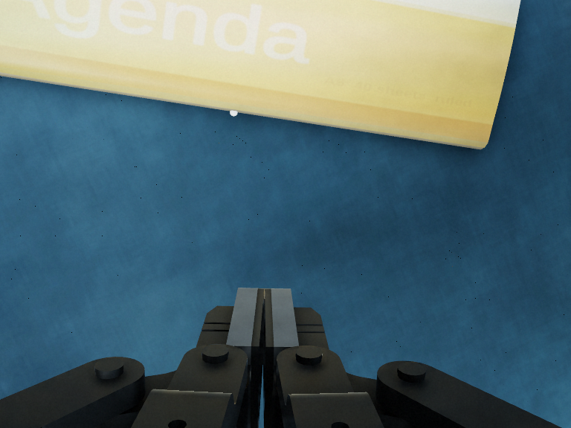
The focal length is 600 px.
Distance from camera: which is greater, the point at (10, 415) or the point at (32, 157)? the point at (32, 157)
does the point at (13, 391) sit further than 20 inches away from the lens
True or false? false
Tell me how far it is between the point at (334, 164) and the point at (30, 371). 5.7 inches
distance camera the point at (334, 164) 9.7 inches
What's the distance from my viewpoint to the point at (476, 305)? 10.4 inches
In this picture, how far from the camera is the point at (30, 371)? 9.2 inches
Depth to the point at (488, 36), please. 9.4 inches
